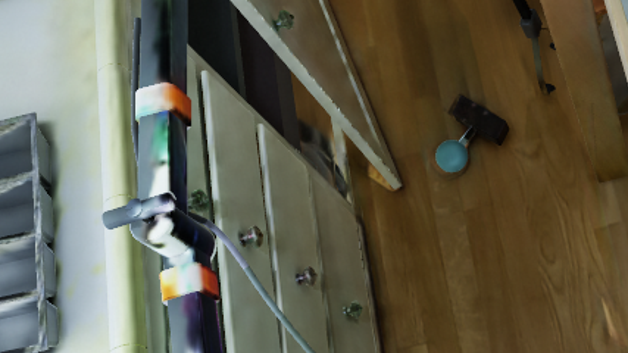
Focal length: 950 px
(1) what depth is the open cabinet door near x=290, y=6 at
Measure in meters. Round it.
Solution: Depth: 1.6 metres.
(2) What's nearer the camera in this picture, pixel x=597, y=165 or pixel x=350, y=22?
Solution: It looks like pixel x=597, y=165 is nearer.
(3) Please determine whether pixel x=427, y=144 is closer to the camera than pixel x=283, y=187.
Solution: nope
(4) Pixel x=194, y=327 nearer to the lens than pixel x=24, y=189?
Solution: yep
(5) Guess how far pixel x=405, y=168 is from the lens. Measure in meters. Round it.
Solution: 1.9 metres or so.
